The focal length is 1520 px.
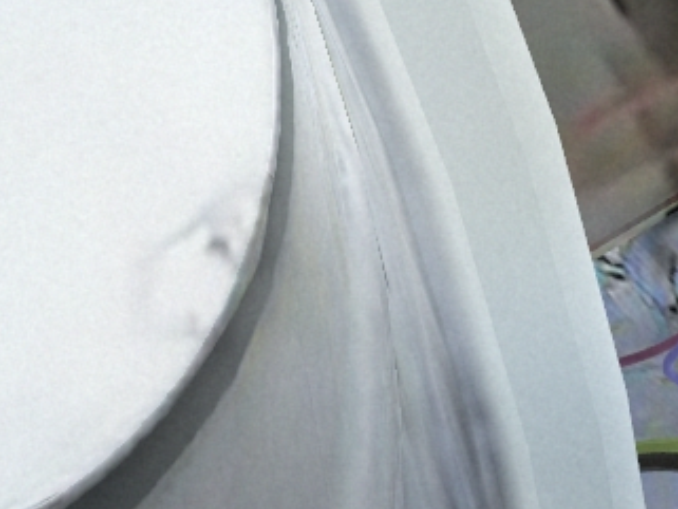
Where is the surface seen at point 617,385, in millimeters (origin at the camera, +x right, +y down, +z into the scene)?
(6, 3, 35)

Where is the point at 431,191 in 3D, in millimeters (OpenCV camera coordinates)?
(2, -1, 33)

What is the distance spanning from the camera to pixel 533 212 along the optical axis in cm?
3.2

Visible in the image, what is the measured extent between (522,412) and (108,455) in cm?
18.3

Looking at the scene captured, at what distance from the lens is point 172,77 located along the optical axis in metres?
0.199

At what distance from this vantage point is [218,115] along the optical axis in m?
0.200

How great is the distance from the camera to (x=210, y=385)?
192 mm

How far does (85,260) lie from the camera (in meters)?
0.205

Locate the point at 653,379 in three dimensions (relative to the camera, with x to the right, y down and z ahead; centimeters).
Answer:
(7.6, 3.0, 37.2)

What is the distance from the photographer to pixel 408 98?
0.032m

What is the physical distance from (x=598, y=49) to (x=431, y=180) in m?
0.228

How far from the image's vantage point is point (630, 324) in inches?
14.43

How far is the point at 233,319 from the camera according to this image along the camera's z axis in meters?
0.198

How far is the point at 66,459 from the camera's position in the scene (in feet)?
0.697
